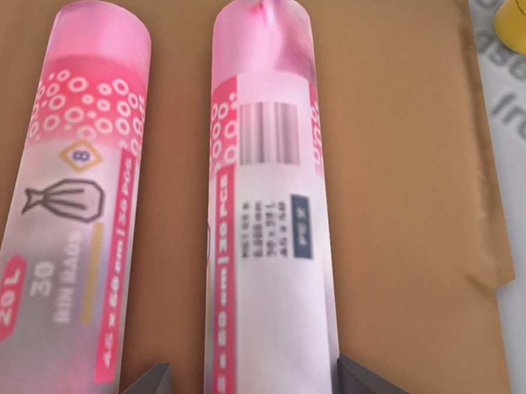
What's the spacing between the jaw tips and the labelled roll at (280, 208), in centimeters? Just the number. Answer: 4.1
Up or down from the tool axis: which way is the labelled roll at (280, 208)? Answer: up
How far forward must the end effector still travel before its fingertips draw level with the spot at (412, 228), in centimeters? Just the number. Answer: 2.9
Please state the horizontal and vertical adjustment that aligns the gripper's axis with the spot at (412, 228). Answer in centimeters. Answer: 4.7 right and 2.7 up
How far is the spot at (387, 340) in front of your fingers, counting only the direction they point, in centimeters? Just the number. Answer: 1.2
